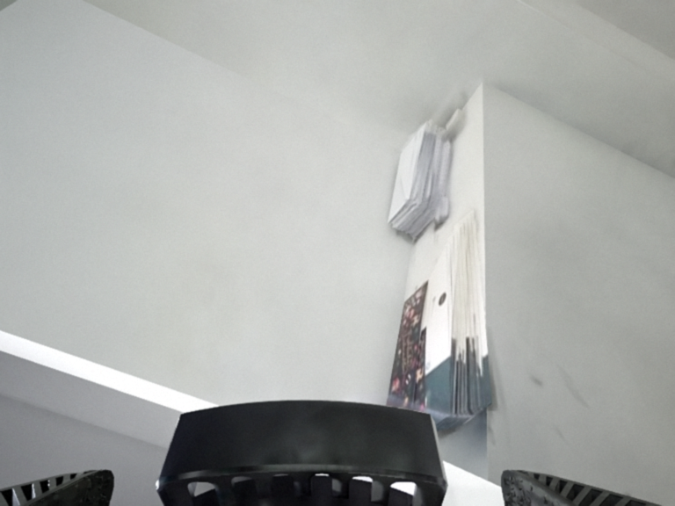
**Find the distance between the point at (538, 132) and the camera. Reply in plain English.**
Roughly 95.5 cm from the viewpoint.

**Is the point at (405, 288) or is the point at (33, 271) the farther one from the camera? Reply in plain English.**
The point at (405, 288) is farther.

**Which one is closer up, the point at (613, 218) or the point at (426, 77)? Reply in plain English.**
That's the point at (613, 218).

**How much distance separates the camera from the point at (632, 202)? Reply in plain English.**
92.9 cm or so.

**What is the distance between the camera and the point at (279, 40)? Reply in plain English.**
Around 102.2 cm.

